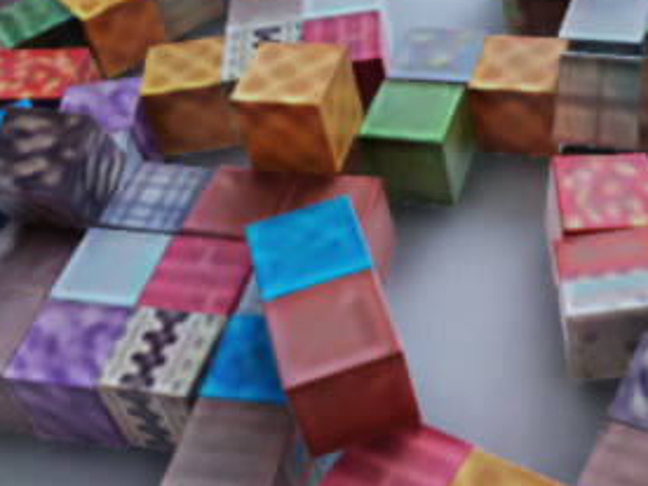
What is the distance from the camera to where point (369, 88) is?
28.0 centimetres

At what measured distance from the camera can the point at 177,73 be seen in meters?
0.29

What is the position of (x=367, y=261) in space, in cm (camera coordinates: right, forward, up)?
(0.8, 19.9, -0.3)

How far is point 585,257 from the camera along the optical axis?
0.22 m

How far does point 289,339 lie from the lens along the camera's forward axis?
191 mm

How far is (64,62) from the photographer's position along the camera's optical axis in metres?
0.30

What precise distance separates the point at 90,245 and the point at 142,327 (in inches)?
1.15

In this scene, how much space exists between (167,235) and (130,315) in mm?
22

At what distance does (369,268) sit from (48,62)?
13.9 cm

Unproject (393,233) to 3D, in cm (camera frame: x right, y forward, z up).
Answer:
(1.5, 25.4, 0.2)

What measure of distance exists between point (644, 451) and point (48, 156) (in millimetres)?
134

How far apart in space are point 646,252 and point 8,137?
0.438 feet

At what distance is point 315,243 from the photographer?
20.5 cm

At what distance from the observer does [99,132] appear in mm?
249

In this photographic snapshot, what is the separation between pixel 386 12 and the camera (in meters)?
0.30

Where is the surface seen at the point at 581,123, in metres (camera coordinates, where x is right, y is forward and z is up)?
(0.056, 0.247, 0.026)

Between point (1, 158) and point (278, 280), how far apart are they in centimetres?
7.8

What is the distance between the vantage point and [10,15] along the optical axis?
0.32m
